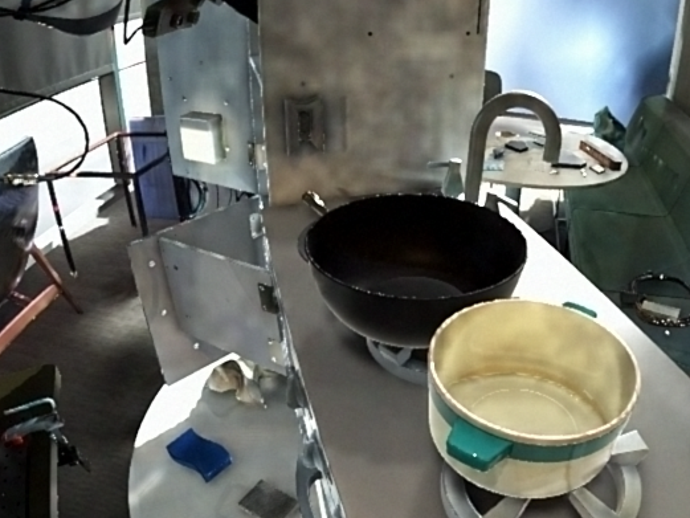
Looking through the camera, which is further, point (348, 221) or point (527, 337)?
point (348, 221)

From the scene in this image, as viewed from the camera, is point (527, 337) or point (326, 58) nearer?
point (527, 337)

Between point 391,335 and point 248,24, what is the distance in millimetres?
632

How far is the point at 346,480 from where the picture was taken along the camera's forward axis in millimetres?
331

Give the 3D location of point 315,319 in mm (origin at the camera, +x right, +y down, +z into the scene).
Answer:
(-26, 53, 485)

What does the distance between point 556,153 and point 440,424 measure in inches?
15.34

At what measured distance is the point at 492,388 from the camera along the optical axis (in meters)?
0.36

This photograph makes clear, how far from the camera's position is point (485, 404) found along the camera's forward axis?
1.127 ft

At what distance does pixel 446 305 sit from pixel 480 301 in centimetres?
2.5

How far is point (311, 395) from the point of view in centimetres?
40.2

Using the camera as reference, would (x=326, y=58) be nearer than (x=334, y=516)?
No

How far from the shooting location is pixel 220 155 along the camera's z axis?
96.4 centimetres

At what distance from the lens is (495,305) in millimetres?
347

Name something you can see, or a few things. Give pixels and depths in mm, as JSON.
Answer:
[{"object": "cream pot", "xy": [501, 402], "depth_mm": 344}, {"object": "black wok", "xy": [371, 286], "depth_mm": 473}, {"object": "blue sponge", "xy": [213, 455], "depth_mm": 888}]

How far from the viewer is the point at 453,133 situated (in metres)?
0.71

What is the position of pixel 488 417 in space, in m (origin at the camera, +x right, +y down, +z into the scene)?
(0.090, 0.102, 0.333)

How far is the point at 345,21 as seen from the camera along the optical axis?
606 millimetres

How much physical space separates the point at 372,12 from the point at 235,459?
730mm
